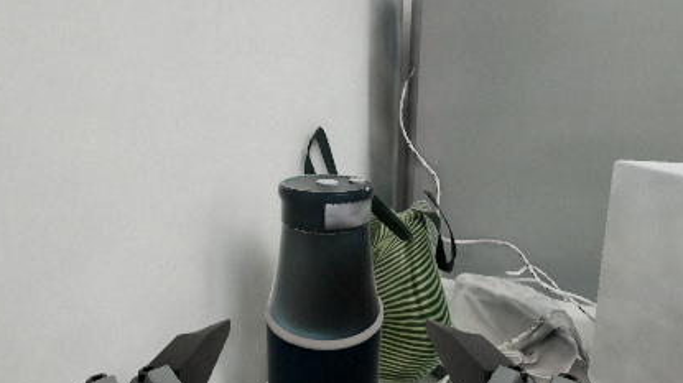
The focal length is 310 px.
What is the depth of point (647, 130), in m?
0.532
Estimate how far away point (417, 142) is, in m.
0.622
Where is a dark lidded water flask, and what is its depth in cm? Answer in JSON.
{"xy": [325, 290], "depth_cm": 21.1}
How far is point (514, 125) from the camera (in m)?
0.579
